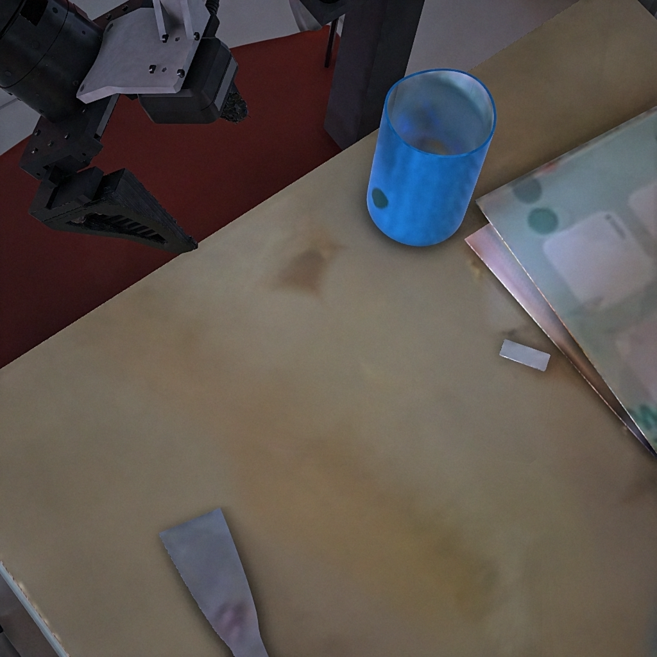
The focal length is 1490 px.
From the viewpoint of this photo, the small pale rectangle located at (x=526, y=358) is 37.6in away.
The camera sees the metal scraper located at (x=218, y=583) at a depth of 34.3in.
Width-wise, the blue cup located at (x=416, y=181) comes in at 2.6in.
